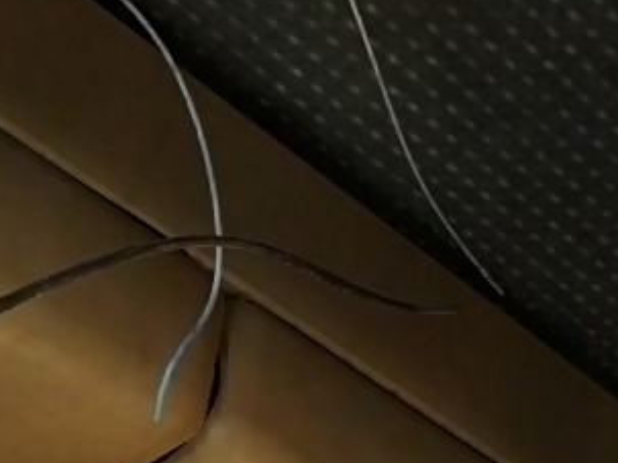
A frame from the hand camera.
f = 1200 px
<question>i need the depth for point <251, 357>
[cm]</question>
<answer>91.5 centimeters</answer>
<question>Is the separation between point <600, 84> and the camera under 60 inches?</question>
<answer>Yes</answer>
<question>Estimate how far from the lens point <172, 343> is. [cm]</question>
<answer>85.7 centimeters</answer>
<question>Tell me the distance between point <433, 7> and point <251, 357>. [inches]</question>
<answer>15.4 inches</answer>
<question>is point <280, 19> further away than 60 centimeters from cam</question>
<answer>Yes</answer>
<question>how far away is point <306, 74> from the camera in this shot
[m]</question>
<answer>1.169 meters</answer>
